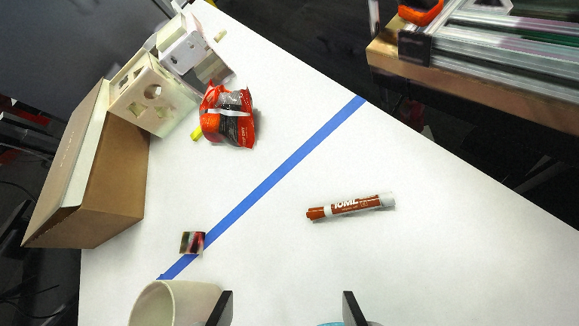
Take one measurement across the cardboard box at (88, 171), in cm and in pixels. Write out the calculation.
True span ≈ 25.5 cm
Edges: (54, 158), (145, 193)
Span in the image = √((145 − 54)² + (193 − 158)²) = 97 px
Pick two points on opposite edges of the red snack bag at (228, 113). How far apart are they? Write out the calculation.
True span ≈ 11.0 cm
Edges: (224, 143), (231, 91)
Span in the image = √((231 − 224)² + (143 − 91)²) = 52 px
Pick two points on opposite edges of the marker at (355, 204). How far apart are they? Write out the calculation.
True span ≈ 9.2 cm
Edges: (324, 211), (394, 197)
Span in the image = √((394 − 324)² + (211 − 197)²) = 71 px
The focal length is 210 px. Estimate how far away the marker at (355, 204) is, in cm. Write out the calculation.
Depth = focal length × true span ÷ span in the image = 210 × 9.2 ÷ 71 = 27.2 cm
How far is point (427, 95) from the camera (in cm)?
29.4
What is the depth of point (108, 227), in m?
0.476
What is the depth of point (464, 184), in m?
0.247
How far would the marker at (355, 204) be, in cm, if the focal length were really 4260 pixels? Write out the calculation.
Depth = focal length × true span ÷ span in the image = 4260 × 9.2 ÷ 71 = 552.0 cm
